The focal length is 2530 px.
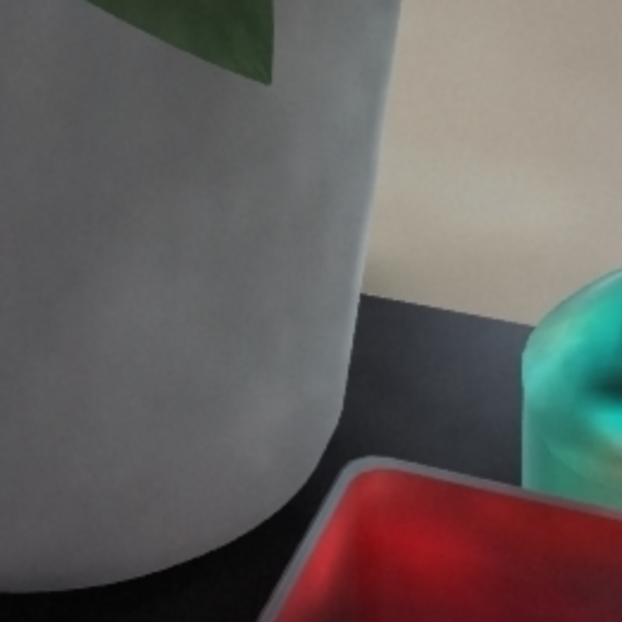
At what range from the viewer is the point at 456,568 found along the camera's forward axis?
0.48 m

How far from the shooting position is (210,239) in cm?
47.2

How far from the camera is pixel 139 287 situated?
1.545 feet

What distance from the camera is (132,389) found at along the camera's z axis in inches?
19.08

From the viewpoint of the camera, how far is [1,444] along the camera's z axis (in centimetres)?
48.6

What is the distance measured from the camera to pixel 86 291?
468mm

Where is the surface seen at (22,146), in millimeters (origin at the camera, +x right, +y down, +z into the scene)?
(-50, -29, 447)

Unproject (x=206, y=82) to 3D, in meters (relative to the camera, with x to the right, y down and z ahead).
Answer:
(-0.019, -0.040, 0.451)

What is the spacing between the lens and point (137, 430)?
19.33 inches

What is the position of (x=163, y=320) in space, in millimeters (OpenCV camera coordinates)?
(-28, 2, 478)

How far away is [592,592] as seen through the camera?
0.47 m

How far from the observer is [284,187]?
0.48 metres
